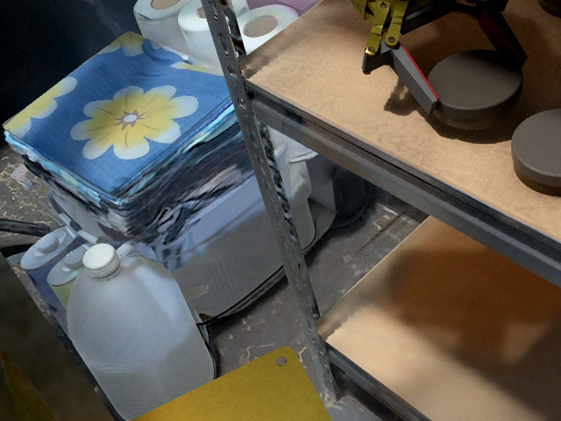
The distance separating the folded sheet @ [88, 138] and pixel [98, 347] is roughly twenty-nine centimetres.
The distance separating pixel [179, 366] and pixel [116, 262] is roughly nineteen centimetres.
The distance separating pixel [158, 373] and pixel [143, 250] is roughly eighteen centimetres.
The distance separating pixel [140, 38] and pixel [143, 404] is roughly fifty-six centimetres.
The folded sheet @ [88, 138] sits one hundred sixteen centimetres from the camera.
Along the camera's viewing axis, pixel [98, 347] is one hundred fifteen centimetres out.
The range from the camera to pixel [140, 38] is one hundred thirty-two centimetres.
The scene depth at pixel [158, 373] is one hundred twenty centimetres.
